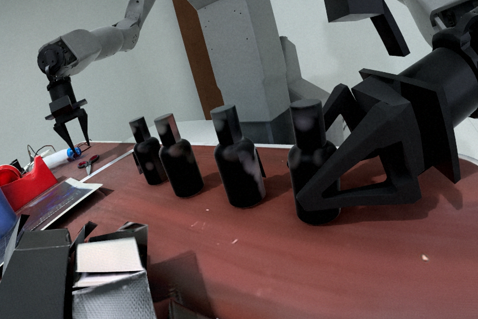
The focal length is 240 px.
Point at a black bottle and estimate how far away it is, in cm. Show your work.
Pixel: (247, 187)
Edge pixels: (221, 179), (262, 165)
Size in the image = sqrt((262 - 221)^2 + (179 - 165)^2) = 43 px
Physical size ≈ 3.8 cm
Distance from the camera = focal length * physical size / size in the image = 240 * 3.8 / 43 = 21.2 cm
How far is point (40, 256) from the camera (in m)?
0.10
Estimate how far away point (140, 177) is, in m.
0.33
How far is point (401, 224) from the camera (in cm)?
13.6
